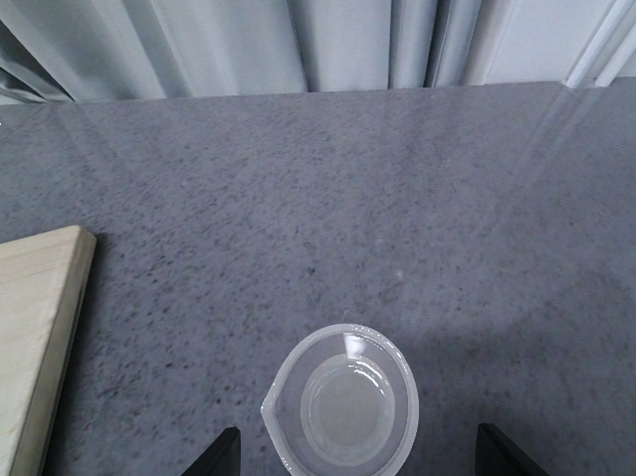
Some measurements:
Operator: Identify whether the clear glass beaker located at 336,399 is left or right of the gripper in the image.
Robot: I'm going with left.
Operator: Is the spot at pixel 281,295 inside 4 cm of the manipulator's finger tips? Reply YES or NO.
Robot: NO.
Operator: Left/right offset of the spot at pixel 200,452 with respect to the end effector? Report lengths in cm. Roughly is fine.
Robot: About 8 cm to the left.
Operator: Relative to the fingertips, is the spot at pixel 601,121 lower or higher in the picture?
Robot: The spot at pixel 601,121 is higher in the picture.
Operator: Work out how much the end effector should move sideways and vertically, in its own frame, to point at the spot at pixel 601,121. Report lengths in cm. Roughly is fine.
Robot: It's 28 cm to the right and 19 cm up in the gripper's frame.
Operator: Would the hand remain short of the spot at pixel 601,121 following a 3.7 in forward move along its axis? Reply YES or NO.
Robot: YES.
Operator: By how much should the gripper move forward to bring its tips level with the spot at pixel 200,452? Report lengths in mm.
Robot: 25 mm.
